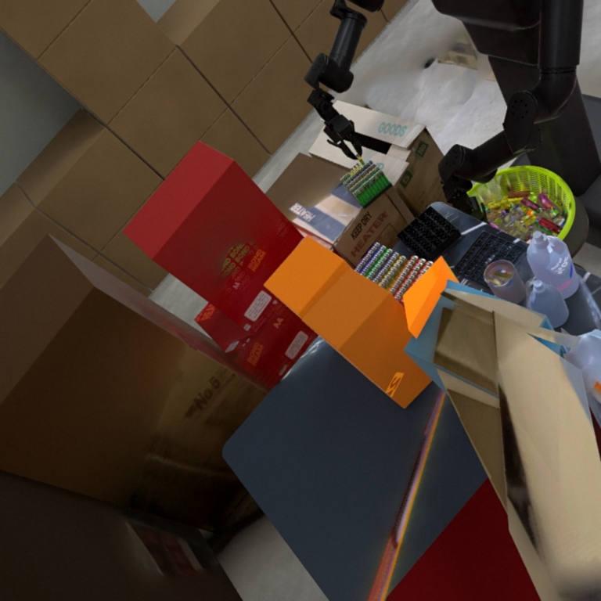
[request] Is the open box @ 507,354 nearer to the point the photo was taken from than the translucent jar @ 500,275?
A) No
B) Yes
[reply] B)
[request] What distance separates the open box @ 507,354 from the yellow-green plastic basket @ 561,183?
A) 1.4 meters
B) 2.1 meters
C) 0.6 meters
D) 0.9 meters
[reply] D)
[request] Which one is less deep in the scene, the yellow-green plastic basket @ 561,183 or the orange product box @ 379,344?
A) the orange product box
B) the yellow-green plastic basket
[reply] A)
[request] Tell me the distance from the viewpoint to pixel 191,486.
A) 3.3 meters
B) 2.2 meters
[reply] B)
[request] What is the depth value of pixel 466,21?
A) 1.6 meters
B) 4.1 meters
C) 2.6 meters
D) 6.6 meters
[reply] A)
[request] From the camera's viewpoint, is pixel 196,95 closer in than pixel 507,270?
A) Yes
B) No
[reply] B)
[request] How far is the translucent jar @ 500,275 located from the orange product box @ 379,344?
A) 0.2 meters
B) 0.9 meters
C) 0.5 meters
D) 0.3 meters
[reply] D)
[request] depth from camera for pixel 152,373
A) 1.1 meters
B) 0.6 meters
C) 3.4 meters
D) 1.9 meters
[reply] D)
